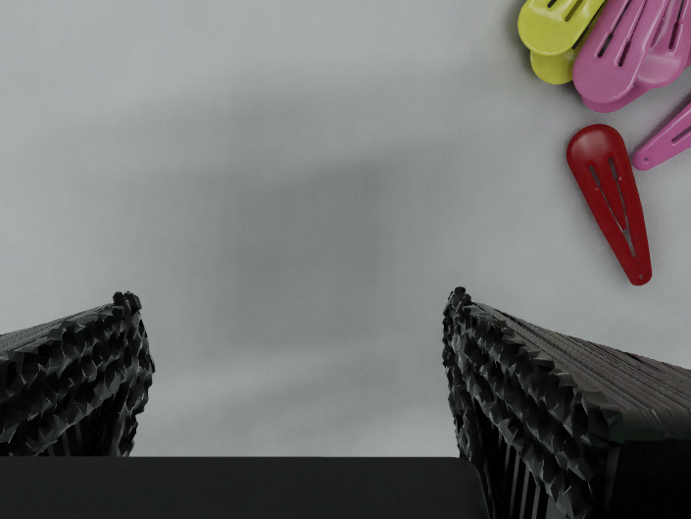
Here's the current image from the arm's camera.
In the actual world, the yellow hair clip at 547,33 is how far from the red hair clip at 582,150?
30mm
Distance from the surface at 12,364 to the pink hair clip at 657,148?
148mm
Does the camera see the surface at 12,364 from a shorter distance than the pink hair clip at 657,148? Reply YES or NO.
YES
From where the camera sits, does the surface at 338,512 lie nearer than the yellow hair clip at 547,33? Reply YES or NO.
YES
Give me the direct distance from the surface at 50,380 to the surface at 93,337.
15mm
What's the distance to the red hair clip at 582,150 from the camera position?
184mm
